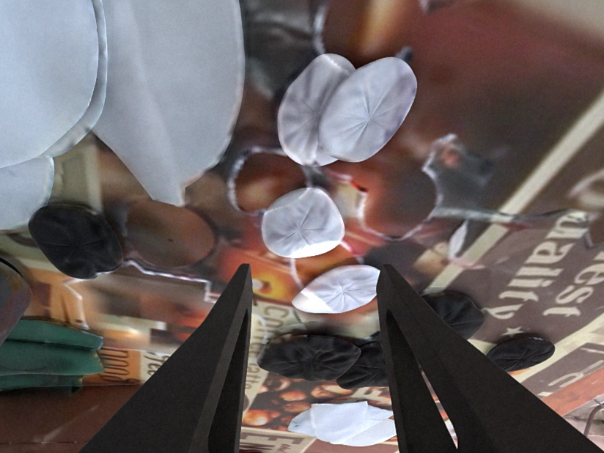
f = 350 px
1. Can you measure the black creased disc @ (278, 350) to the white rounded sheet @ (186, 56) (m)?
0.164 metres.
2. Compute the depth of the white rounded sheet @ (186, 56) in camera coordinates. [m]
0.102 metres.
3. Checking: how far is the white creased disc @ (350, 132) from my camera right now (m)?
0.110 metres.
